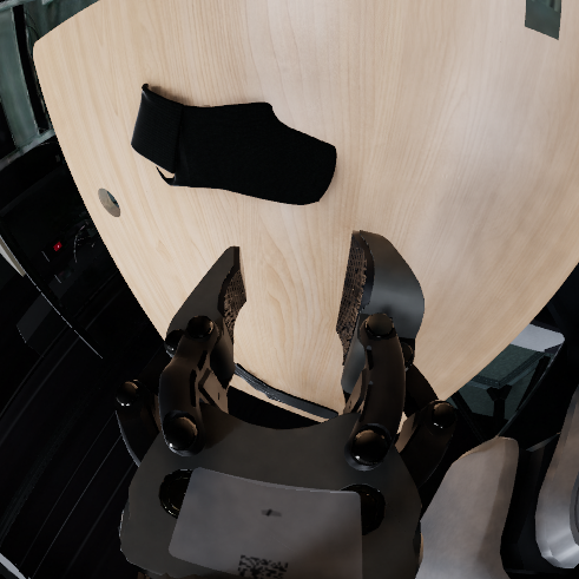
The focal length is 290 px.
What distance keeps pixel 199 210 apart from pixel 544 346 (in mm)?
856

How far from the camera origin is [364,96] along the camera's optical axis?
0.458 ft

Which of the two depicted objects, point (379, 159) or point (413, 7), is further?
point (379, 159)

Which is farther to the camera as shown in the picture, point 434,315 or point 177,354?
point 434,315

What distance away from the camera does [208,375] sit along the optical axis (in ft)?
0.258

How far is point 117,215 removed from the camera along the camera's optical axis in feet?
1.184

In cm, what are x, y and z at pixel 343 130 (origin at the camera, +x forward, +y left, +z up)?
(16.2, -3.5, 9.9)

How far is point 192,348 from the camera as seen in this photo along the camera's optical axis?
7.8 cm

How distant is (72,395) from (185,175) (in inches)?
70.08

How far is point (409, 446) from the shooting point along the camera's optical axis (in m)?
0.068

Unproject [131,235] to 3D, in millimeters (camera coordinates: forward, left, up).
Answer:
(374, 227, 73)

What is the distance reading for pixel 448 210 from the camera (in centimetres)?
17.2

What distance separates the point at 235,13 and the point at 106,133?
20.5 cm

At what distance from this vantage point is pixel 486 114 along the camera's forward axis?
0.116 m

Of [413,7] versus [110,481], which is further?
[110,481]

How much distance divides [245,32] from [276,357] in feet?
1.406

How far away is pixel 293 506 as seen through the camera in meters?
0.054
